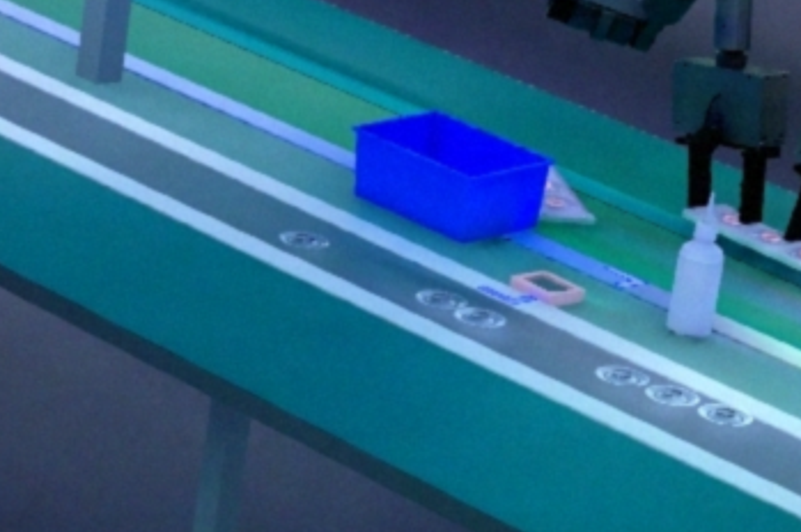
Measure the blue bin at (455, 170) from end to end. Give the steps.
True size ≈ 22.3 cm
Endpoints: (356, 137), (538, 214)
Size in pixels = sqrt((538 - 356)^2 + (214 - 137)^2) = 198 px
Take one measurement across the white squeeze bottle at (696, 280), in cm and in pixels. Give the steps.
True size ≈ 11.9 cm
Endpoints: (687, 336), (706, 227)
Size in pixels = sqrt((706 - 687)^2 + (336 - 227)^2) = 111 px
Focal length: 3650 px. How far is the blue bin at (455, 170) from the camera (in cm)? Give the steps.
Distance = focal length * true size / size in pixels = 3650 * 22.3 / 198 = 411.1 cm
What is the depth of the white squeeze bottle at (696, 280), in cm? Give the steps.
Distance = focal length * true size / size in pixels = 3650 * 11.9 / 111 = 391.3 cm
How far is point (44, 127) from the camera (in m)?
4.190
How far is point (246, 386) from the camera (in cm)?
350.0
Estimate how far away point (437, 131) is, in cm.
419.9
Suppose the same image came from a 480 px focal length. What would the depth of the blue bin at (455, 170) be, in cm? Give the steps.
Distance = focal length * true size / size in pixels = 480 * 22.3 / 198 = 54.1 cm
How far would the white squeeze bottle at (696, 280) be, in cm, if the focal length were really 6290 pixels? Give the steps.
Distance = focal length * true size / size in pixels = 6290 * 11.9 / 111 = 674.3 cm
